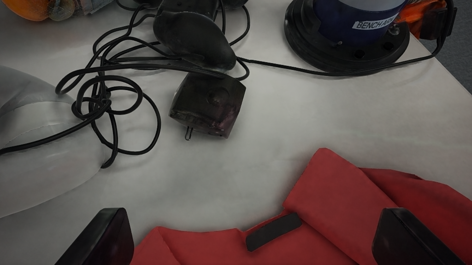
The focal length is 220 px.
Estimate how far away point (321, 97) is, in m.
0.262
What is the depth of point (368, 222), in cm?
18.6
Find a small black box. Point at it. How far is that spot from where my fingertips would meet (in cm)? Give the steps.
Where the fingertips would meet: pixel (248, 203), depth: about 8.9 cm
Small black box: pixel (204, 107), depth: about 19.7 cm
Ahead = object depth - fingertip depth = 19.7 - 8.9 = 10.8 cm
Right of the fingertips: about -3.3 cm
Down from the fingertips: about -5.0 cm
Straight-line distance = sqrt(ahead^2 + right^2 + down^2) = sqrt(10.8^2 + (-3.3)^2 + (-5.0)^2) = 12.4 cm
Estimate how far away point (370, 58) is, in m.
0.263
